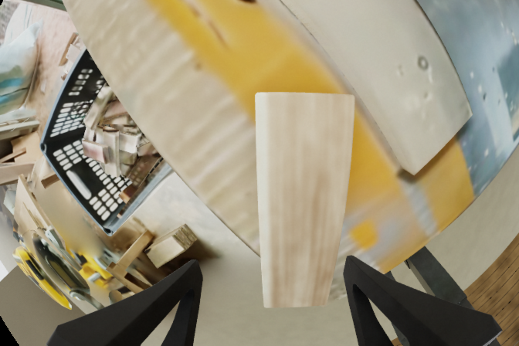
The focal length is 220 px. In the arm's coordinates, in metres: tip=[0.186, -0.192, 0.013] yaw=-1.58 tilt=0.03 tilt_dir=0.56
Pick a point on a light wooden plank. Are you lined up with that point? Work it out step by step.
Light wooden plank: pixel (310, 149)
Going straight down, the gripper lands at: (272, 243)
Gap right in the image ≈ 0.021 m
Gap up in the image ≈ 0.054 m
Image right, in the arm's axes = (cos(yaw), sin(yaw)) = (cos(-1.58), sin(-1.58)) = (-0.009, -1.000)
Image up, in the arm's axes = (-sin(yaw), cos(yaw)) = (1.000, -0.009)
Move = gap right * image right + gap up * image up = 0.021 * (-0.009, -1.000) + 0.054 * (1.000, -0.009) = (0.054, -0.021) m
New position = tip + move = (0.186, -0.192) + (0.054, -0.021) = (0.240, -0.213) m
Distance to move = sqrt(0.054^2 + (-0.021)^2) = 0.058 m
Lined up (within 0.02 m)? 0.058 >= 0.02, so no
